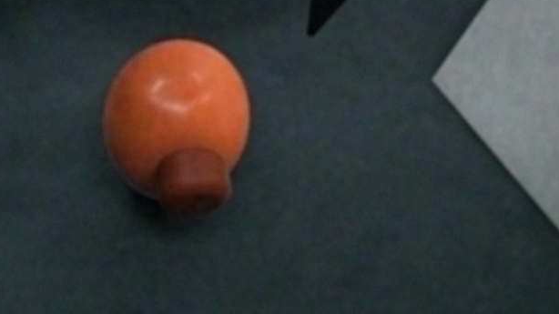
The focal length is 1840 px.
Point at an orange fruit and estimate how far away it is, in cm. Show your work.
Pixel: (158, 122)
Opposite edges: (153, 197), (198, 42)
Apparent size = sqrt((198 - 153)^2 + (197 - 42)^2) = 161 px
Physical size: about 3.5 cm
Depth = focal length * physical size / apparent size = 1840 * 3.5 / 161 = 40.0 cm
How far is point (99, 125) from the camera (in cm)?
43.5
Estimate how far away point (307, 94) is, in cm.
44.4
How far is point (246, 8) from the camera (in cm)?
46.7
